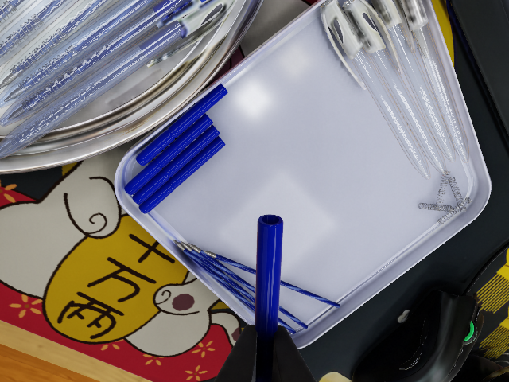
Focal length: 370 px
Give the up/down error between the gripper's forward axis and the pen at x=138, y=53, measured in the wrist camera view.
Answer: up by 7.4 cm
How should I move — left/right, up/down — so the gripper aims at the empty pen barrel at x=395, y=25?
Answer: right by 6.4 cm, then up by 8.6 cm
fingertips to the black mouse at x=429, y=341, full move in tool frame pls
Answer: right by 12.4 cm, then down by 13.0 cm, then forward by 13.7 cm
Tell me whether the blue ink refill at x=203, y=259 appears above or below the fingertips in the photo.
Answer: above
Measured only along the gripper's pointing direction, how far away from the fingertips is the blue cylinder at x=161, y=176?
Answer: roughly 9.3 cm
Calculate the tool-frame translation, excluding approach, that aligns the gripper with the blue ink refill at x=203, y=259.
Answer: left by 3.6 cm, then down by 4.0 cm
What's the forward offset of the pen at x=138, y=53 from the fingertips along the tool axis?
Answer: roughly 8.5 cm
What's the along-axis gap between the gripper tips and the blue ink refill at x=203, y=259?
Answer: roughly 10.4 cm
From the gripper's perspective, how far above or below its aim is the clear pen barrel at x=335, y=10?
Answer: up by 9.2 cm
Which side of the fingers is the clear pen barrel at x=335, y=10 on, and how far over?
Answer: right by 3.1 cm
